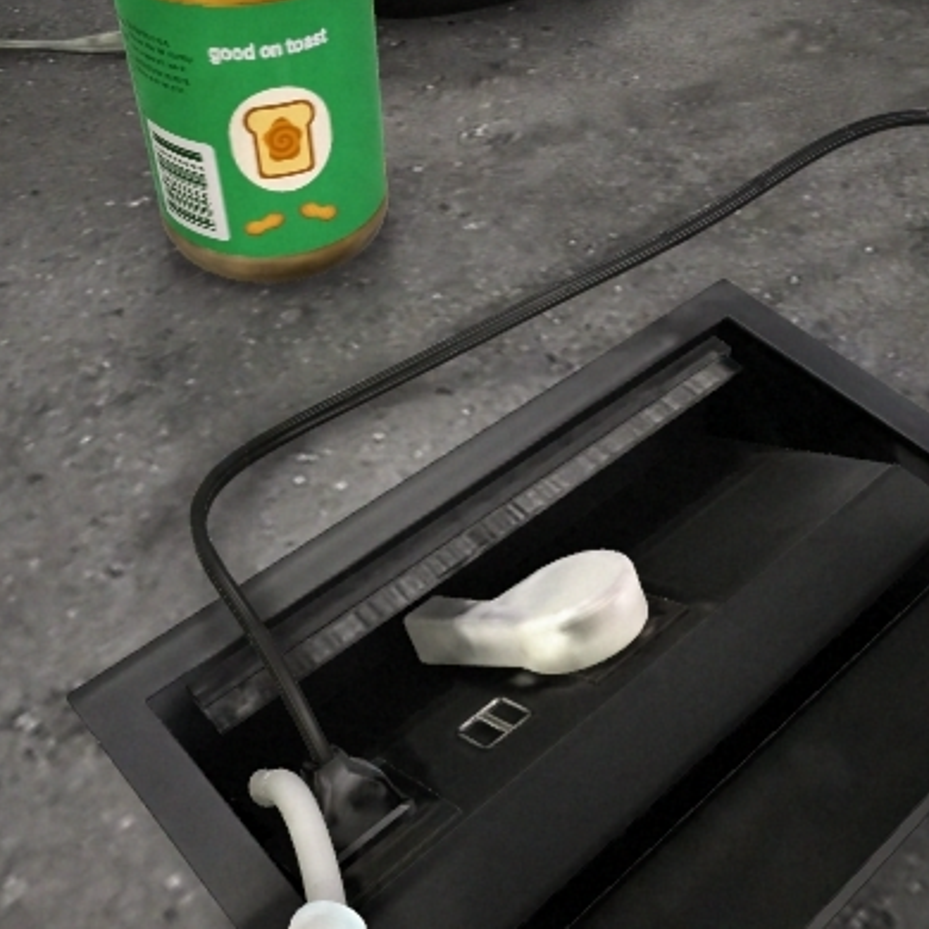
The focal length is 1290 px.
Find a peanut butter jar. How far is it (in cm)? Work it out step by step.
Location: (272, 151)
Edge pixels: (138, 109), (380, 92)
Size in the image = sqrt((380 - 138)**2 + (109 - 92)**2) = 243 px
Physical size ~ 7.0 cm
Depth = focal length * physical size / size in the image = 1290 * 7.0 / 243 = 37.2 cm
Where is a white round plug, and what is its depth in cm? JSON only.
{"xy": [572, 608], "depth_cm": 32.2}
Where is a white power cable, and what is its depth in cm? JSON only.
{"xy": [339, 915], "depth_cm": 24.4}
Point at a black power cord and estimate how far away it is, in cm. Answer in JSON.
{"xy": [363, 794], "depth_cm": 28.7}
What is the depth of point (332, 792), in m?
0.284
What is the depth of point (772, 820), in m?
0.254
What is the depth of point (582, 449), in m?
0.368
